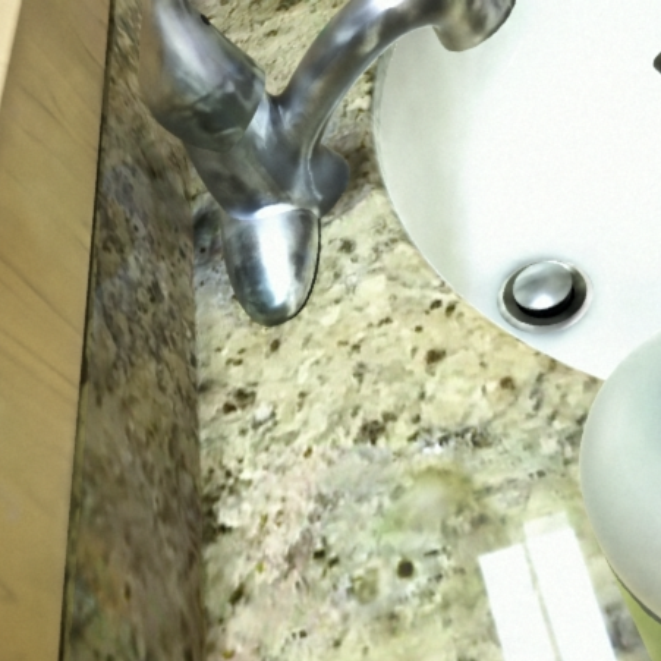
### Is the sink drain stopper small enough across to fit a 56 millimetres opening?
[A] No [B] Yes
[B]

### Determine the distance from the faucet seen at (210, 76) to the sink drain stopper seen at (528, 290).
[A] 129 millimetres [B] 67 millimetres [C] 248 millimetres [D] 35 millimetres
[C]

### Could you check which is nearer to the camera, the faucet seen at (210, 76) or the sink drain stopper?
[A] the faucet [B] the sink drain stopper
[A]

